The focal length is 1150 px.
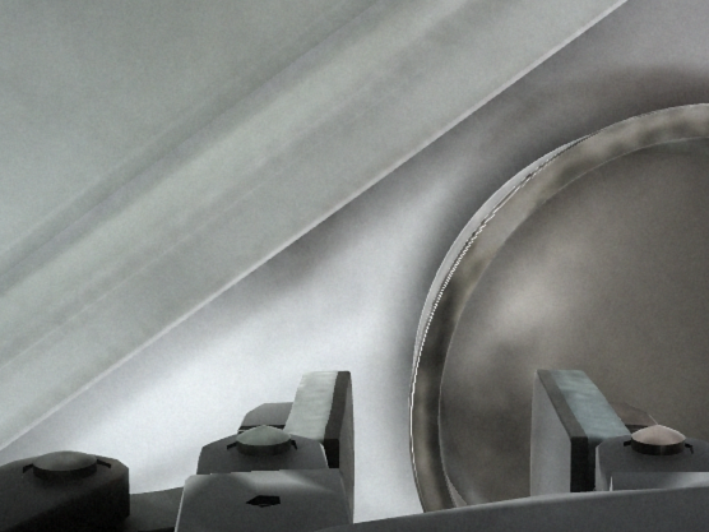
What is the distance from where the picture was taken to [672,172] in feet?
0.67

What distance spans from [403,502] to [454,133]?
68 mm

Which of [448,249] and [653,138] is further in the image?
[448,249]

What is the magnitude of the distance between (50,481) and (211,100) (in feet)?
0.30

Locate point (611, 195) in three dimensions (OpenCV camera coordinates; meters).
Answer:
(0.046, -0.012, 0.203)

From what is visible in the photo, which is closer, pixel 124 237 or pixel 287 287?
pixel 124 237

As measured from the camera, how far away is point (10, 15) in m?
0.18

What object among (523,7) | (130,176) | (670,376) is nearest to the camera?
(523,7)

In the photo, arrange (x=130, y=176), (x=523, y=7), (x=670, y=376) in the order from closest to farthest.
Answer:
(x=523, y=7)
(x=130, y=176)
(x=670, y=376)

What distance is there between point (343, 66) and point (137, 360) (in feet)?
0.21

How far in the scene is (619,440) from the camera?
0.12 metres

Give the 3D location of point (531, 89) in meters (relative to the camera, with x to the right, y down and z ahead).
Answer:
(0.030, -0.030, 0.198)

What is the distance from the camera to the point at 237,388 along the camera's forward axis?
20.1 centimetres

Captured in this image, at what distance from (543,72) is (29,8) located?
0.278 feet

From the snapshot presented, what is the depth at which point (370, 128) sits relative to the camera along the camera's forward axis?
16.2 cm

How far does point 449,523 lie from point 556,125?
0.597 feet

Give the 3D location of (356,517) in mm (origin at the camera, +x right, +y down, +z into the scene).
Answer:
(0, 46, 211)

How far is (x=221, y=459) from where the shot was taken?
11.1 centimetres

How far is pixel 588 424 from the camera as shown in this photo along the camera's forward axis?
0.416 ft

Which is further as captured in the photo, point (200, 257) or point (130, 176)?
point (130, 176)

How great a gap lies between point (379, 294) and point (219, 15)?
5.5 centimetres

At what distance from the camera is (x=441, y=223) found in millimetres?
200

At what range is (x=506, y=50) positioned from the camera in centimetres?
16.3
